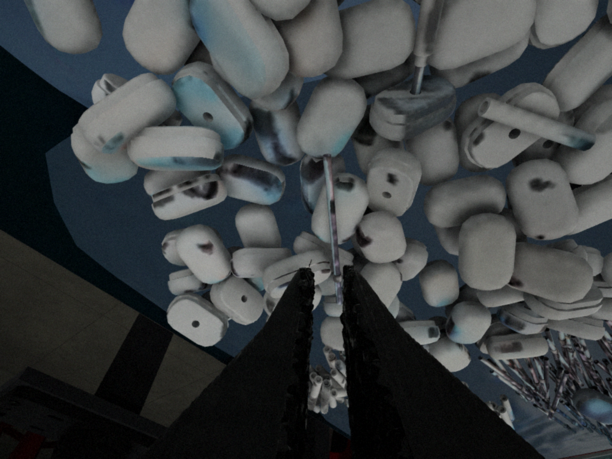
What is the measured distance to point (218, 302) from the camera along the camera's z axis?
17.1 centimetres

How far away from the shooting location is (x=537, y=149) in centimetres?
13.4

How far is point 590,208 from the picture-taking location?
0.134m

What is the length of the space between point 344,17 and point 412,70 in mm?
34

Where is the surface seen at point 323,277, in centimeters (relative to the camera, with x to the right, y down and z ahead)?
(0.8, 2.3, 15.4)

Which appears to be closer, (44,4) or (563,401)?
(44,4)

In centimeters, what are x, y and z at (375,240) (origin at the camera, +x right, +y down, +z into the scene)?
(2.9, 0.5, 13.7)

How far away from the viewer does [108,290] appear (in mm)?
220

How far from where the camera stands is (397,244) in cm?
14.2

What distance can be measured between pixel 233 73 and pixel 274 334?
7.3 cm

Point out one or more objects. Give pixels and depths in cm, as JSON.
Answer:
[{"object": "metal rod", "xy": [327, 170], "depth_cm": 12.3}]

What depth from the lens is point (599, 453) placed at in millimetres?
347

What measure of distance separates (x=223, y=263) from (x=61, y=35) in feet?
0.356

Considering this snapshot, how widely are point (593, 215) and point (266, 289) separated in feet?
0.467

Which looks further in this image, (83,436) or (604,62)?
(83,436)

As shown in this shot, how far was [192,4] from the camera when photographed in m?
0.088

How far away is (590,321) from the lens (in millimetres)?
181

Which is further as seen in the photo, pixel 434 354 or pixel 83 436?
pixel 83 436
